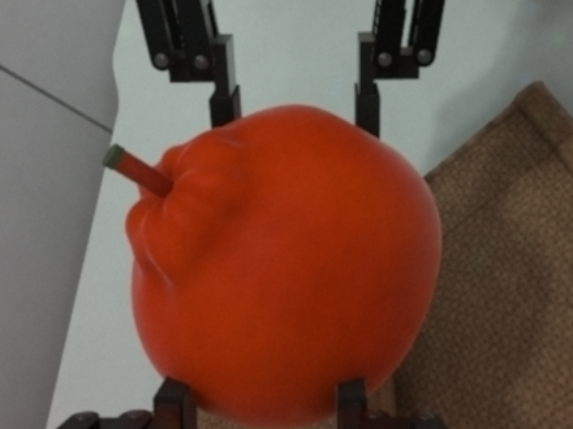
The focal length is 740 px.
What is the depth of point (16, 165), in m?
0.497
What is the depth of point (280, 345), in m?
0.162
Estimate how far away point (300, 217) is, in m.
0.161
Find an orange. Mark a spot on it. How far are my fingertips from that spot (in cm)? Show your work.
Where the fingertips would meet: at (265, 406), depth: about 18.0 cm
Orange: at (280, 256), depth: about 16.0 cm
Forward = object depth - fingertip depth = 16.0 - 18.0 = -2.0 cm
Right of the fingertips: about 0.5 cm
Down from the fingertips: about -3.7 cm
Distance = sqrt(forward^2 + right^2 + down^2) = sqrt((-2.0)^2 + 0.5^2 + (-3.7)^2) = 4.2 cm
